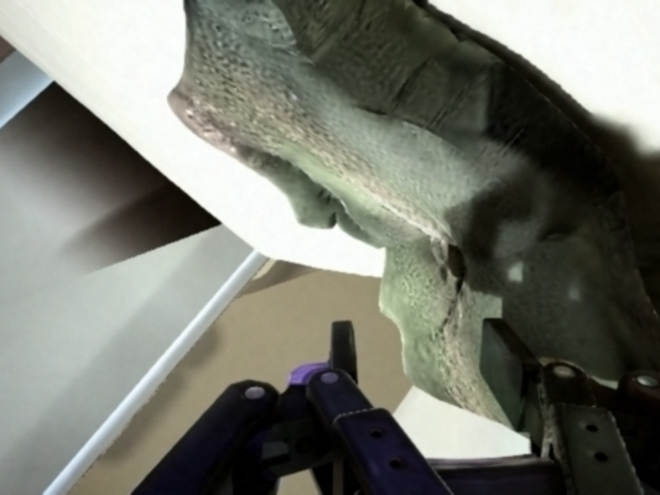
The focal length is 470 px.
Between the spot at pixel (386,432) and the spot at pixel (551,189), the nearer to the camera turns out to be the spot at pixel (386,432).
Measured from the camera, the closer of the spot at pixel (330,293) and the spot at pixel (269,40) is the spot at pixel (269,40).
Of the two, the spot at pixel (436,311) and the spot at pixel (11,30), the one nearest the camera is the spot at pixel (436,311).
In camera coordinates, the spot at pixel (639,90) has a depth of 14.5 cm.
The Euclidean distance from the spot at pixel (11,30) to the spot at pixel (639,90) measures 105.6 cm.
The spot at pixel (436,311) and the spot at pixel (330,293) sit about 151.0 cm from each other.
